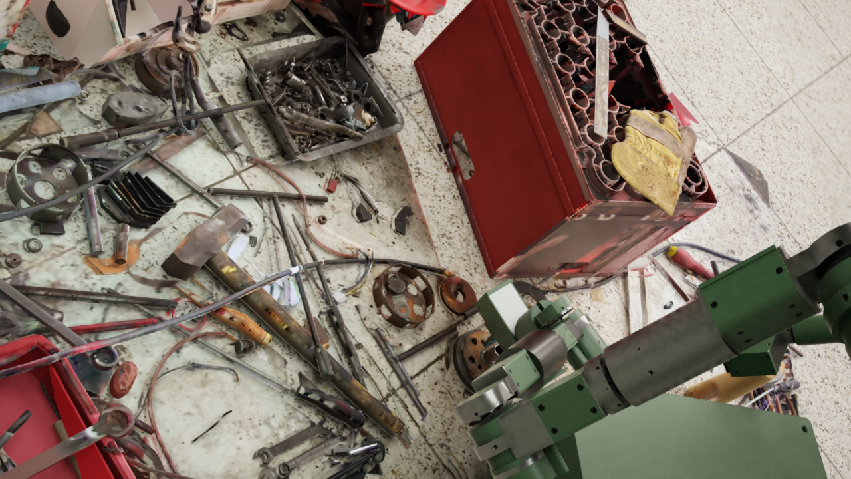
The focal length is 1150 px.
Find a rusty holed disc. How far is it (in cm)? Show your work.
Pixel: (399, 322)
Opposite edges: (384, 270), (423, 322)
Apparent span = √((423 − 384)² + (322 − 270)²) = 65 px
Physical span ≈ 10.5 cm
Depth = focal length × physical span / apparent span = 1150 × 10.5 / 65 = 185.8 cm
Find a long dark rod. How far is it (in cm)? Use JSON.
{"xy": [110, 299], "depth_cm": 147.8}
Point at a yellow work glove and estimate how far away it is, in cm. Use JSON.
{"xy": [665, 167], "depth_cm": 184.6}
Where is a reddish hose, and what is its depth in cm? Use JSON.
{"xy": [255, 159], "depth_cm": 173.9}
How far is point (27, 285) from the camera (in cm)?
142.1
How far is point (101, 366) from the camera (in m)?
1.397
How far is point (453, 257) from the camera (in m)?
1.892
